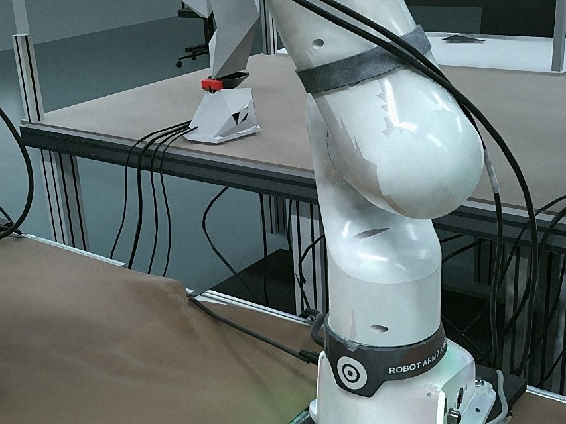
Operator: From where this photo was taken, how far away is the spot at pixel (170, 407)? Report lengths in feet.
Robot: 3.2
Operator: i need the depth for the spot at pixel (314, 394)
Report lengths in feet.
Robot: 3.3
Operator: I want to know how far the spot at pixel (314, 394) is from the spot at pixel (170, 407). Report lengths in feet.
Robot: 0.6
Operator: How far away from the viewer does the spot at pixel (69, 242) sit? Report lengths in feet.
Robot: 8.4
